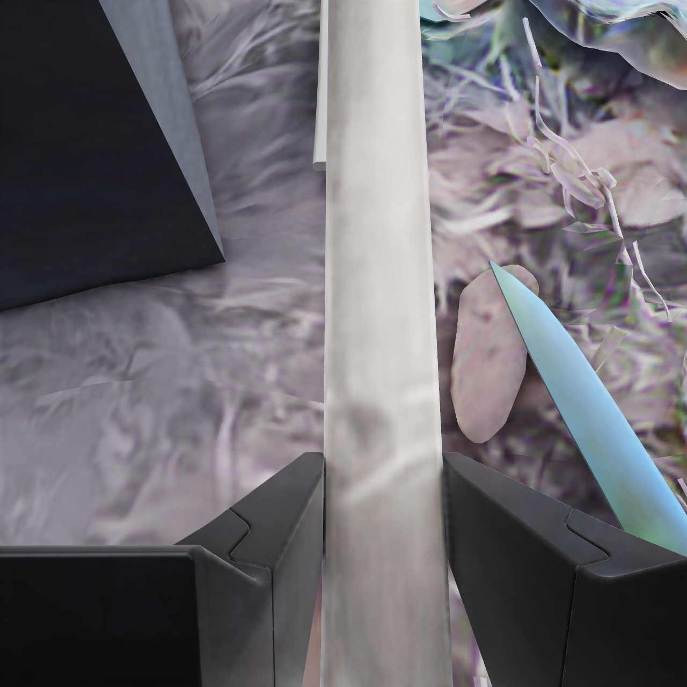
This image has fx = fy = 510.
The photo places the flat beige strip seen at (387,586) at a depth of 91 millimetres.
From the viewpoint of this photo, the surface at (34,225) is 150 millimetres away.
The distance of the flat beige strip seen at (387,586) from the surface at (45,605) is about 69 millimetres.
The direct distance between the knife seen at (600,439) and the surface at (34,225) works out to 177 millimetres.
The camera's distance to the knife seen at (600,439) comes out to 151 millimetres.
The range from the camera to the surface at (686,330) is 185 millimetres.
